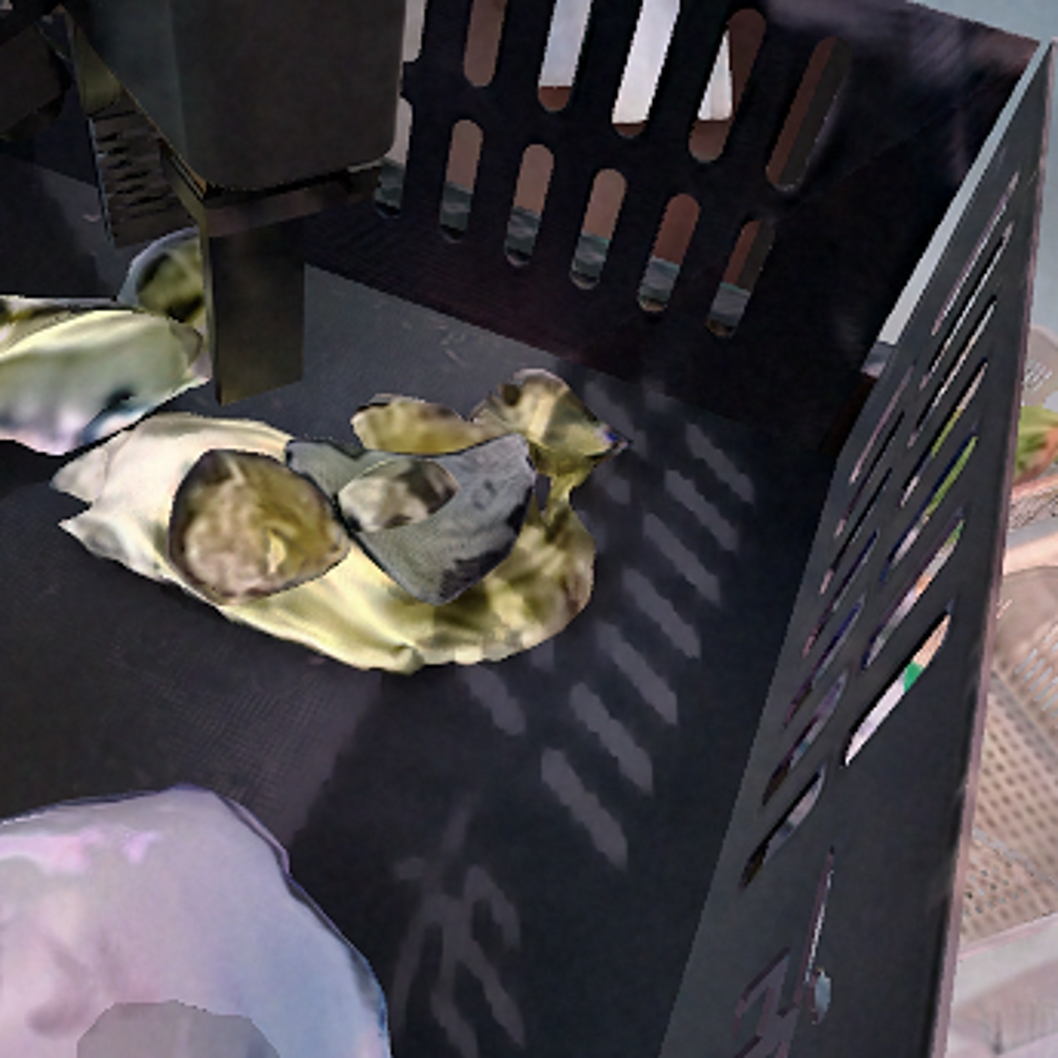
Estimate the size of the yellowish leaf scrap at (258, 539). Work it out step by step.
True span ~ 4.8 cm
Edges: (178, 486), (315, 577)
Apparent span = sqrt((315 - 178)**2 + (577 - 486)**2) = 164 px
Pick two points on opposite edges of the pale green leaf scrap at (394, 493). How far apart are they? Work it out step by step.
True span ~ 3.6 cm
Edges: (341, 507), (455, 478)
Apparent span = sqrt((455 - 341)**2 + (507 - 478)**2) = 118 px
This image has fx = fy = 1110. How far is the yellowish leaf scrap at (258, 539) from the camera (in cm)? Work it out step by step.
Depth = focal length * true span / apparent span = 1110 * 4.8 / 164 = 32.5 cm
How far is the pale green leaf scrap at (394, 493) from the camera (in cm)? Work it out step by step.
Depth = focal length * true span / apparent span = 1110 * 3.6 / 118 = 33.9 cm
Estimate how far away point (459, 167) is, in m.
1.55
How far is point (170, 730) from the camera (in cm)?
30.2
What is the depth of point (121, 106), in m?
0.29
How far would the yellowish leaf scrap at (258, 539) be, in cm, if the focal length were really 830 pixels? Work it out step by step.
Depth = focal length * true span / apparent span = 830 * 4.8 / 164 = 24.3 cm
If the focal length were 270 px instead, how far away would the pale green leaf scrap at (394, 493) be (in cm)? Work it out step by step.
Depth = focal length * true span / apparent span = 270 * 3.6 / 118 = 8.2 cm
